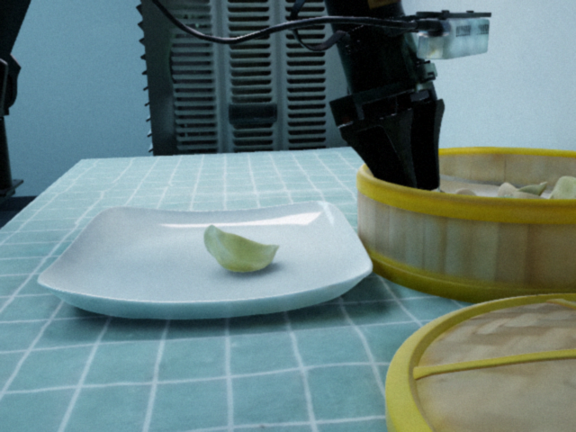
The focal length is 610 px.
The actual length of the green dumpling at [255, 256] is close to 2 inches.
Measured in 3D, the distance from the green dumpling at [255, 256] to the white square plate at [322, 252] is 3 inches.
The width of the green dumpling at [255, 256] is 1 inch.
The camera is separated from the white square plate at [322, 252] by 20 inches.
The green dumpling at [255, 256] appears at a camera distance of 18 inches.
